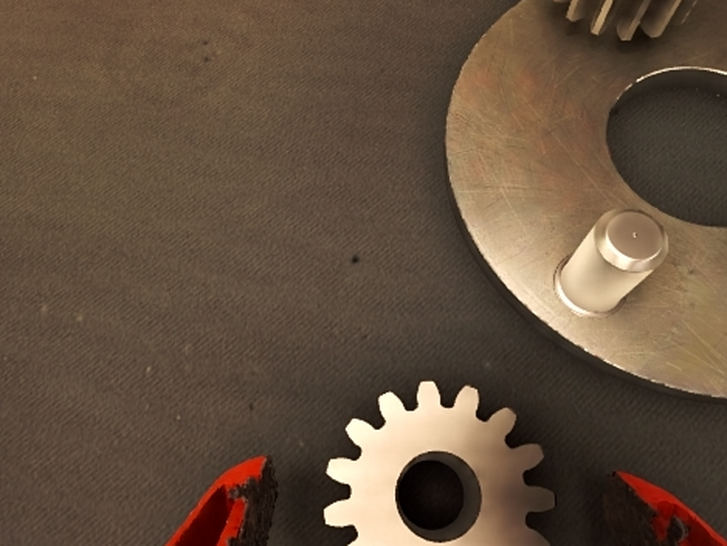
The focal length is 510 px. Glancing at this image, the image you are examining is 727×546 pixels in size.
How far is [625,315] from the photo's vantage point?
0.387 feet

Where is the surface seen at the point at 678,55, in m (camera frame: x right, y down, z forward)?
(0.090, -0.062, 0.147)

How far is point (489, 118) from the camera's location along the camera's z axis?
143 mm

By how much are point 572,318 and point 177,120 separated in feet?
0.417

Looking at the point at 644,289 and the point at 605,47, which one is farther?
the point at 605,47

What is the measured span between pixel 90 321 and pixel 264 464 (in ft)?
0.242

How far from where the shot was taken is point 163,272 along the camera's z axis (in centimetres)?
14.1

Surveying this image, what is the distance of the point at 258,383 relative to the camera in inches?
4.98

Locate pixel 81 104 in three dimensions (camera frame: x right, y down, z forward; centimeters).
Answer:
(-8.7, -5.1, 16.6)

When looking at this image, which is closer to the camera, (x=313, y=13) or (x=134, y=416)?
(x=134, y=416)

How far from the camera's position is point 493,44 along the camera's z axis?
0.504ft

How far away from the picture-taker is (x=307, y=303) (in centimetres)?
13.4

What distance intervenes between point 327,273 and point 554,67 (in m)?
0.088

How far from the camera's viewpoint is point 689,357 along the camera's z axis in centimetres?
11.3

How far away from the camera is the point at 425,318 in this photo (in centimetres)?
13.0

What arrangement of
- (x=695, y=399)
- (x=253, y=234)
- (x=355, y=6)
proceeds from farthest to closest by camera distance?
1. (x=355, y=6)
2. (x=253, y=234)
3. (x=695, y=399)

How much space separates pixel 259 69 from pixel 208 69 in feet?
0.054
